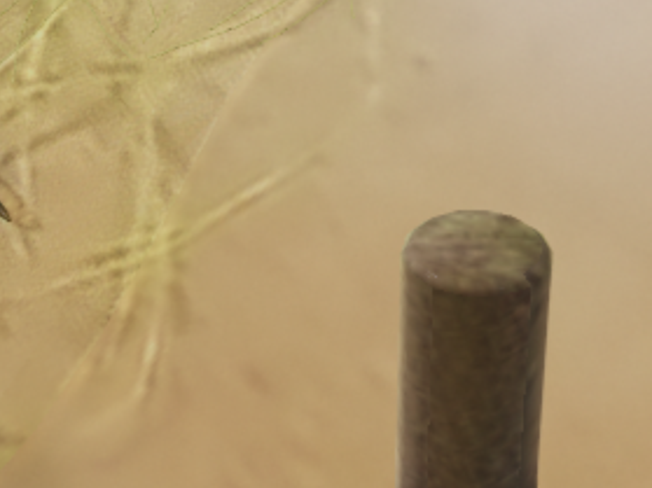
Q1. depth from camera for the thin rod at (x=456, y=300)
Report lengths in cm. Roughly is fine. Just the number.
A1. 9

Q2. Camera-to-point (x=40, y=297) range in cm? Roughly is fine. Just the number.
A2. 31

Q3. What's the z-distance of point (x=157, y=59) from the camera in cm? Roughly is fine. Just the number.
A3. 32

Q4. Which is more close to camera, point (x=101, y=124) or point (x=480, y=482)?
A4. point (x=480, y=482)

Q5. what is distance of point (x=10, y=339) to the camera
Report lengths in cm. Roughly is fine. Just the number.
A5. 31

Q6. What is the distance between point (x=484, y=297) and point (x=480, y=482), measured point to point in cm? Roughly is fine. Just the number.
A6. 1

